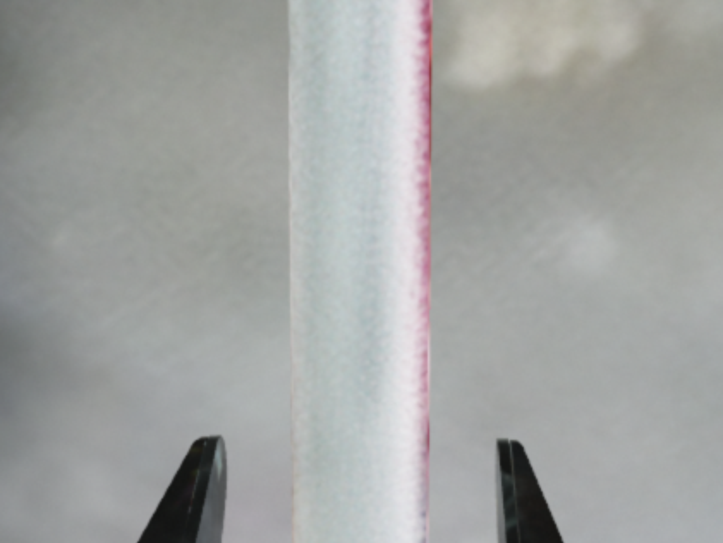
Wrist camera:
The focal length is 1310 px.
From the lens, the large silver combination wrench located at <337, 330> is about 13.1 centimeters away.
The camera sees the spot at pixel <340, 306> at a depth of 13.0 centimeters.
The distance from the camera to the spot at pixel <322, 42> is 12.7 centimeters.
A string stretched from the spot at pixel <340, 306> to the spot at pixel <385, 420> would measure 1.2 centimeters.
